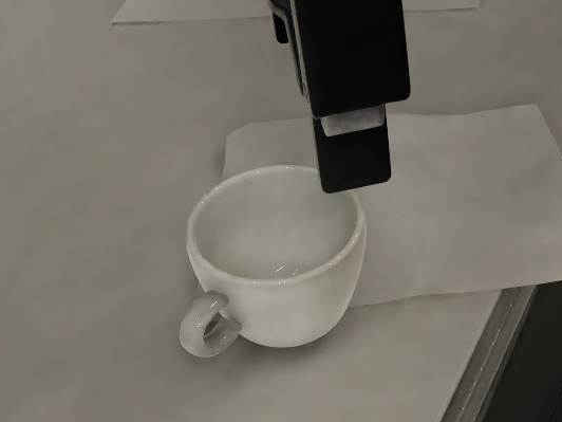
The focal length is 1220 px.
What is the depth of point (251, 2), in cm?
63.7
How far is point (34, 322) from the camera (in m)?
0.49
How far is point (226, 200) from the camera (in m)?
0.46
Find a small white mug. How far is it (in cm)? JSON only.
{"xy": [288, 287], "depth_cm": 41.2}
